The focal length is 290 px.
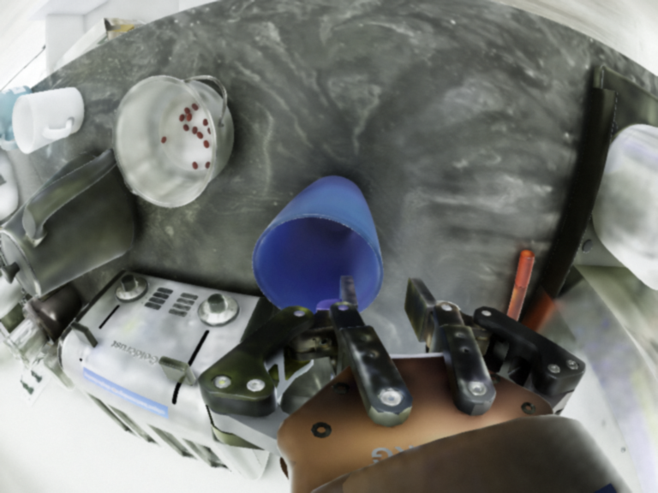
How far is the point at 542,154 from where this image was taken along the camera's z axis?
0.225 metres

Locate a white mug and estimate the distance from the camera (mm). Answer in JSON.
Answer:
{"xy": [44, 127], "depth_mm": 189}

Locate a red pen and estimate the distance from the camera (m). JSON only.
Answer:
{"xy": [518, 298], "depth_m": 0.296}

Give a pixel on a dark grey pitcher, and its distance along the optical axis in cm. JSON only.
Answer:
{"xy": [52, 225], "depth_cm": 20.4}

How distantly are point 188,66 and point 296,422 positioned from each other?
0.992 ft

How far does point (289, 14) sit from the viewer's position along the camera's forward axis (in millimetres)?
194

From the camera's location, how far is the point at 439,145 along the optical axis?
0.240 meters

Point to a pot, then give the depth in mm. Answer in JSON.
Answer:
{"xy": [174, 171], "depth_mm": 279}

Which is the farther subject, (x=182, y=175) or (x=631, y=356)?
(x=182, y=175)

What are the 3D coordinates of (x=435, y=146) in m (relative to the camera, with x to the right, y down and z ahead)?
(0.098, -0.091, 0.242)

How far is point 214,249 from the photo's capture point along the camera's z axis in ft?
1.088

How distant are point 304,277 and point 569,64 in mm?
332

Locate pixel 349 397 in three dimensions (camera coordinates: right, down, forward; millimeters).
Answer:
(6, 43, 74)

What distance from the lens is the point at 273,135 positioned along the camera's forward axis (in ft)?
0.836

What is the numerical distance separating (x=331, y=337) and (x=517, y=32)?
29.2 cm

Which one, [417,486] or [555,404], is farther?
[555,404]

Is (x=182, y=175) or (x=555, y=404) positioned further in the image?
(x=182, y=175)

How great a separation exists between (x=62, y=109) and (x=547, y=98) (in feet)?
1.732

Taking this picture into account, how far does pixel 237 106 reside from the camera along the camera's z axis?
24.2cm

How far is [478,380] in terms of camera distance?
0.069 meters

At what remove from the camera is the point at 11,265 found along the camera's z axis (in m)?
0.174
